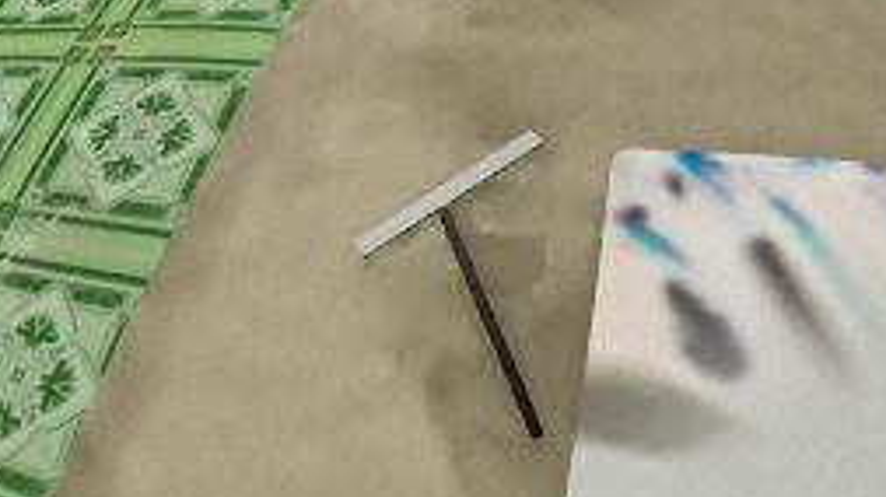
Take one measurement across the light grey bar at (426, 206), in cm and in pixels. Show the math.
Physical size ~ 13.4 cm
Edge pixels: (357, 251), (537, 136)
Apparent size = sqrt((537 - 357)**2 + (251 - 136)**2) = 214 px
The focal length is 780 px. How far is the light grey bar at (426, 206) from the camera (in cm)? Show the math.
Distance from the camera = focal length * physical size / apparent size = 780 * 13.4 / 214 = 48.8 cm
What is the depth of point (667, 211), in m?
0.424
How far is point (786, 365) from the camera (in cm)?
36.4
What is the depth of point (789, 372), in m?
0.361
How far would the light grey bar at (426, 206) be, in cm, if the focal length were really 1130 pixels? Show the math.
Distance from the camera = focal length * physical size / apparent size = 1130 * 13.4 / 214 = 70.8 cm
